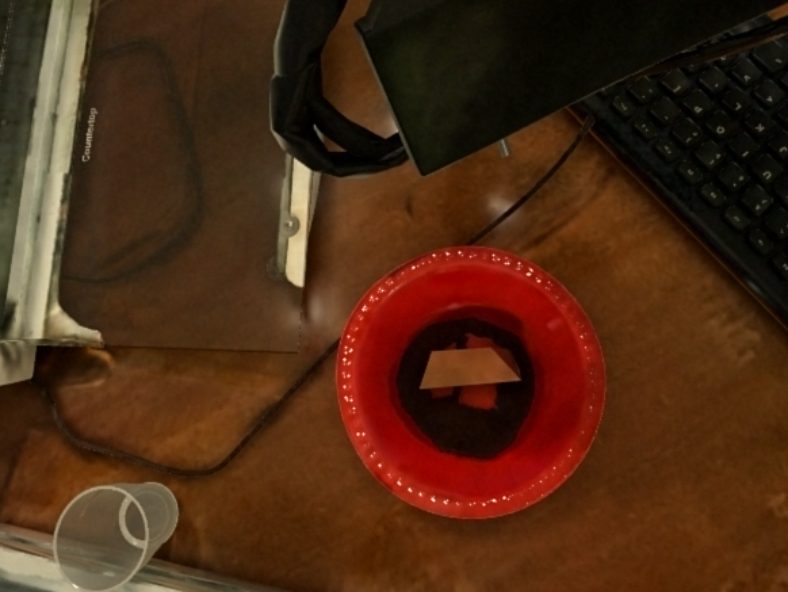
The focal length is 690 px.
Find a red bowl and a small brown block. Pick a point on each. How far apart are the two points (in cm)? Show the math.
Red bowl: pixel (428, 431), depth ≈ 41.3 cm
Small brown block: pixel (474, 371), depth ≈ 40.2 cm
Gap in the image plane ≈ 4.7 cm
Depth gap = 41.3 - 40.2 = 1.1 cm
Distance = √(gap in the image plane² + depth gap²) = √(4.7² + 1.1²) = 4.8 cm
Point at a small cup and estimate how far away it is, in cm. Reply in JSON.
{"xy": [119, 522], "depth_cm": 41.9}
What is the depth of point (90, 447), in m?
0.428
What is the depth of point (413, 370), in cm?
42.3
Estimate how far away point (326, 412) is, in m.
0.427
